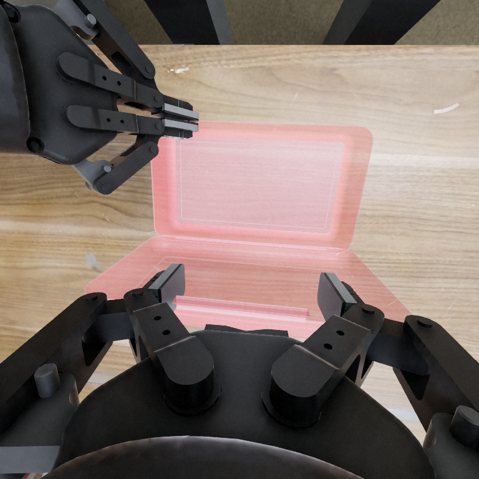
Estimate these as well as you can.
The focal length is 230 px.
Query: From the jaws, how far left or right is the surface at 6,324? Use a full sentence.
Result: Seen from the wrist camera, the surface at 6,324 is offset from the fingertips by 39.3 cm to the left.
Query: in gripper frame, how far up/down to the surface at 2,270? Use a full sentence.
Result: The up/down offset of the surface at 2,270 from the tool axis, in the gripper frame, is 7.3 cm down.
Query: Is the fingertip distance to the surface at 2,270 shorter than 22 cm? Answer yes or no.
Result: no
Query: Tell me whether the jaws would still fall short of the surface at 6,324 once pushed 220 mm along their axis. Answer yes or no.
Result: no
